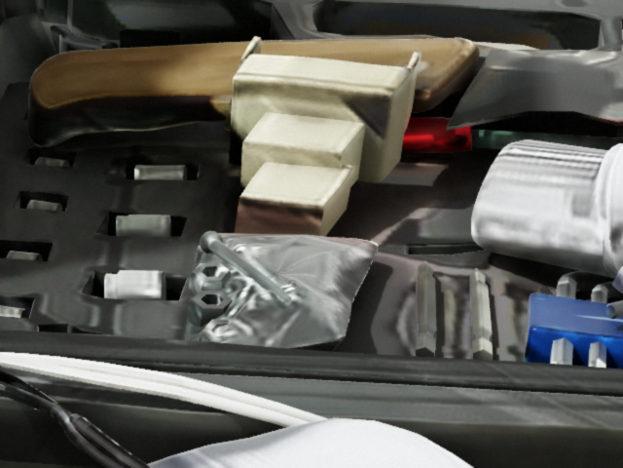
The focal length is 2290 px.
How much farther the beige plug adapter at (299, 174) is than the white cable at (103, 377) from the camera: fourteen centimetres.
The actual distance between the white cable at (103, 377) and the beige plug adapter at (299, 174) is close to fifteen centimetres.
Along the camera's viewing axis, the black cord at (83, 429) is forty-eight centimetres out.
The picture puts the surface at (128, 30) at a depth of seventy-five centimetres.
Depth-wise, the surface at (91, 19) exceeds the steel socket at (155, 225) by ten centimetres.
